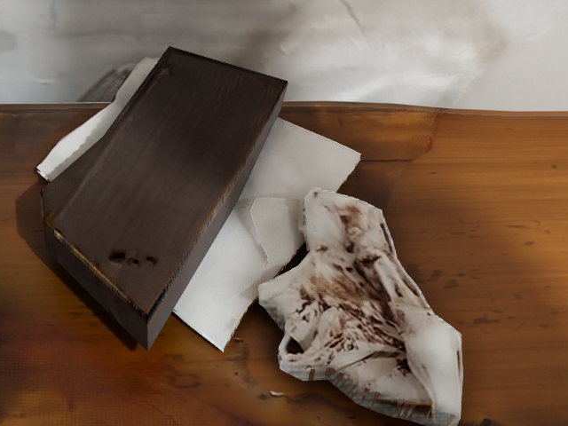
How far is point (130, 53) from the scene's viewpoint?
0.553 meters

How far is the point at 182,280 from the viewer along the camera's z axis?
42.8cm

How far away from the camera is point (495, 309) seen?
0.462 m

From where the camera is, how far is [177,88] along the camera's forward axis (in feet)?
1.599

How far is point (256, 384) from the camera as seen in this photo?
42.6 centimetres

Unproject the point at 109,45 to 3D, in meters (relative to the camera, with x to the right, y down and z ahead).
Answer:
(-0.083, -0.080, 0.548)

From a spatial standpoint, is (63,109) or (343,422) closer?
(343,422)

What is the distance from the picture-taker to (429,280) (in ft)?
1.538

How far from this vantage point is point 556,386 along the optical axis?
1.442 ft

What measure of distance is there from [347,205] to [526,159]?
0.349 feet

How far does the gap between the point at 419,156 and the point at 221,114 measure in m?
0.097

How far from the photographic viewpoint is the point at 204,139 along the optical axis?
18.38 inches

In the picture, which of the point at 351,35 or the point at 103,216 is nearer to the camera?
the point at 103,216

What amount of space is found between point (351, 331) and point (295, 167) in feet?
0.287

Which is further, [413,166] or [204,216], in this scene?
[413,166]

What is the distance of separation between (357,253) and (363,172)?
0.068 metres

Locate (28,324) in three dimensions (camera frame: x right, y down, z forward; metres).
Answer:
(-0.096, 0.042, 0.435)
